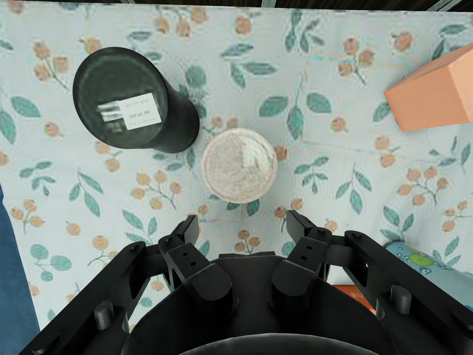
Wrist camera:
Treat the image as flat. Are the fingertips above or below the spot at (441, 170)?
In the image, the fingertips are below the spot at (441, 170).
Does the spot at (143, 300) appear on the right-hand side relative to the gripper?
No.
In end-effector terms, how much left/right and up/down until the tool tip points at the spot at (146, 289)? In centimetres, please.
16.7 cm to the left and 17.6 cm down.
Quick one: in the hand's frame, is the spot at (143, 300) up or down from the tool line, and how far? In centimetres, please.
Shift 19.9 cm down.
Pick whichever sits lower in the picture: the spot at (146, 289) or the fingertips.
The spot at (146, 289) is lower in the picture.
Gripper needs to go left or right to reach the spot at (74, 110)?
Left, as far as I can tell.
